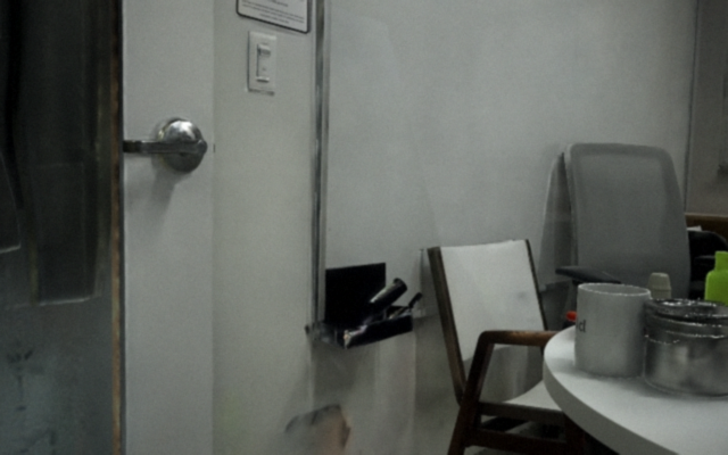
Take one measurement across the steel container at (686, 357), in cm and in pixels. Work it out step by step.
True size ≈ 6.6 cm
Edges: (679, 394), (691, 334)
Apparent size = √((691 − 679)² + (394 − 334)²) = 61 px
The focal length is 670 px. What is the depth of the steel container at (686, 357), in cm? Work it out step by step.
Depth = focal length × true size ÷ apparent size = 670 × 6.6 ÷ 61 = 72.5 cm
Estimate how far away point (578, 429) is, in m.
1.452
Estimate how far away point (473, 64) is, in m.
1.930
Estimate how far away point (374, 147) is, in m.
1.649
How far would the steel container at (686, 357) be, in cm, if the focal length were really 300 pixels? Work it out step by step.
Depth = focal length × true size ÷ apparent size = 300 × 6.6 ÷ 61 = 32.5 cm
